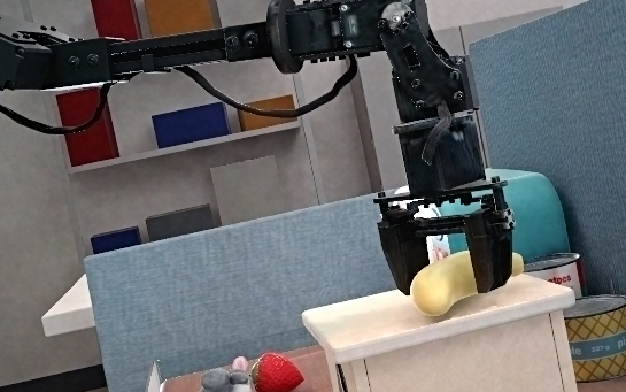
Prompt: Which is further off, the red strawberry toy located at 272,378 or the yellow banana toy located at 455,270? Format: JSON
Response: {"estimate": "red strawberry toy"}

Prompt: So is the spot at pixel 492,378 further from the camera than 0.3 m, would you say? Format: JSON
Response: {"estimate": true}

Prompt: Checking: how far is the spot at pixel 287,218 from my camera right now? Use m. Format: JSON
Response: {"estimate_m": 1.197}

